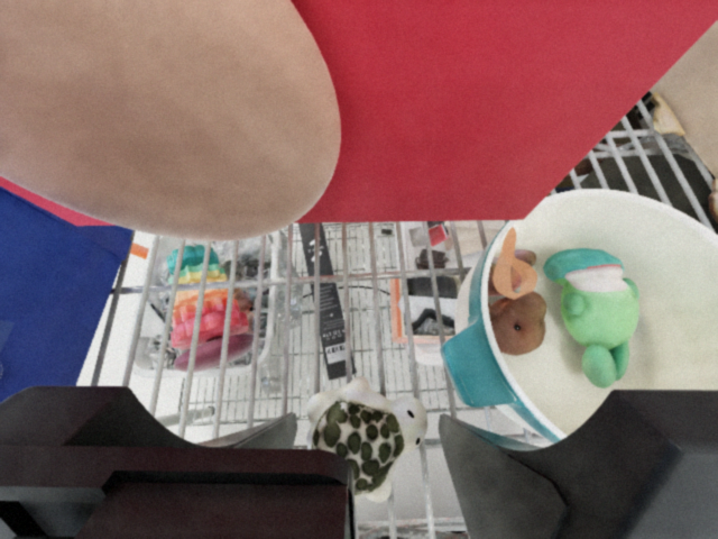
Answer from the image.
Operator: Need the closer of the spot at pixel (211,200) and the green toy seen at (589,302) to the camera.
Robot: the spot at pixel (211,200)
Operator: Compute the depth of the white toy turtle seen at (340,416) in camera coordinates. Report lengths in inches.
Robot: approx. 6in
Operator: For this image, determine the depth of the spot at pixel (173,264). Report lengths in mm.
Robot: approx. 602mm
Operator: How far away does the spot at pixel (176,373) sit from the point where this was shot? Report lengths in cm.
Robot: approx. 61cm
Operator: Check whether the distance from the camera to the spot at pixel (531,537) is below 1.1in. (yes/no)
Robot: no
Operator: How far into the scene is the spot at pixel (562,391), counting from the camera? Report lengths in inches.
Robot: approx. 7in
